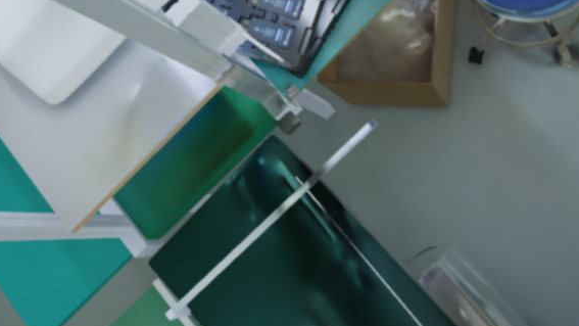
I need to know which is nearer the camera, the spot at x=293, y=42 or the spot at x=428, y=63.
[A] the spot at x=428, y=63 [B] the spot at x=293, y=42
Answer:
[B] the spot at x=293, y=42
distance from camera to the tray at x=338, y=5?
[A] 3.1 ft [B] 4.6 ft
Answer:
[B] 4.6 ft
Say how far the tray at x=338, y=5 is from the spot at x=545, y=24.
[A] 2.5 ft [B] 4.1 ft
Answer:
[A] 2.5 ft
The spot at x=375, y=86 or the spot at x=253, y=9, which one's closer?
[A] the spot at x=375, y=86 [B] the spot at x=253, y=9
Answer:
[B] the spot at x=253, y=9
Checking: how far is the spot at x=268, y=37 from my camera right now?
[A] 9.9 ft [B] 4.7 ft
Answer:
[B] 4.7 ft
How far away from the viewer does the spot at x=545, y=24 sit?
[A] 3.2 ft [B] 6.2 ft
Answer:
[B] 6.2 ft
